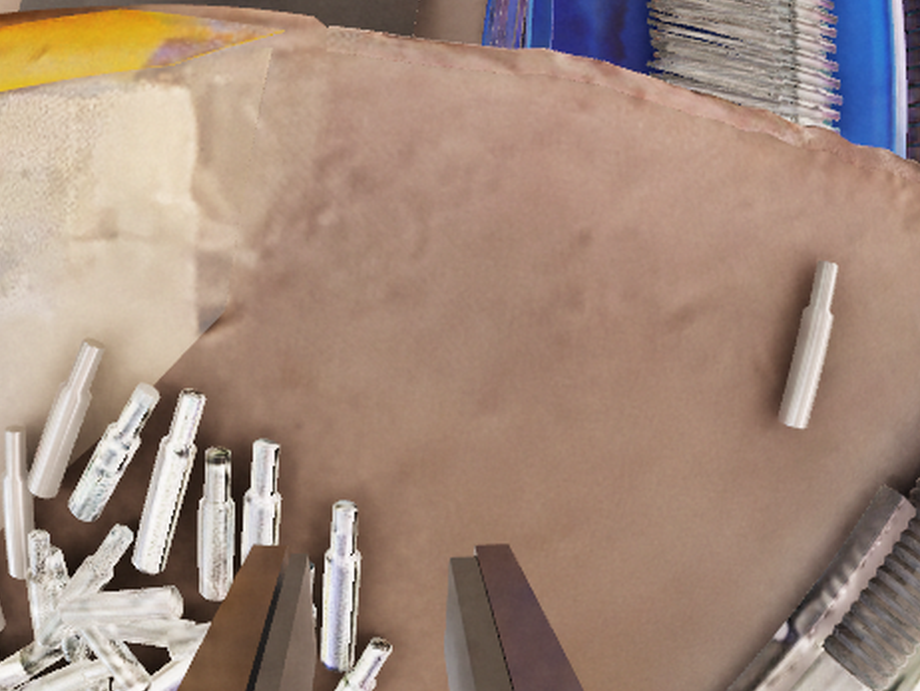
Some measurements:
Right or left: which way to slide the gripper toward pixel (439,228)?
I'm going with right.
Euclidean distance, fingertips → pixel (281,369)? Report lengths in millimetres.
Something like 85 mm.
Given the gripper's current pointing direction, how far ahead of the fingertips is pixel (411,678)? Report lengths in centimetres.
7.9 cm or so.
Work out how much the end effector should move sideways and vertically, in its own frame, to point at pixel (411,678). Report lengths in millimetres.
The gripper should go 9 mm right and 81 mm down.
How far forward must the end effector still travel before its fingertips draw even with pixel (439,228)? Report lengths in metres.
0.081 m along the approach axis.
